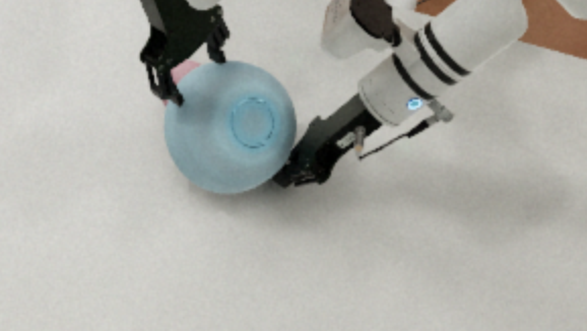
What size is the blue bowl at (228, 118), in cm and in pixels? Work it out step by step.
Real size ≈ 13.9 cm
Edge pixels: (230, 60), (230, 192)
Size in the image = 192 - 60 = 132 px
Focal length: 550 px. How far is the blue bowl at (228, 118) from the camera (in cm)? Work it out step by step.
Depth = focal length × real size / size in the image = 550 × 13.9 / 132 = 57.9 cm
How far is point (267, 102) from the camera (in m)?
0.56
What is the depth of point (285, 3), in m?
0.71
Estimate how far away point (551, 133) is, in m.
0.66
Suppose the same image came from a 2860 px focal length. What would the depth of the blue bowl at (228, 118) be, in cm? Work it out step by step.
Depth = focal length × real size / size in the image = 2860 × 13.9 / 132 = 301.2 cm
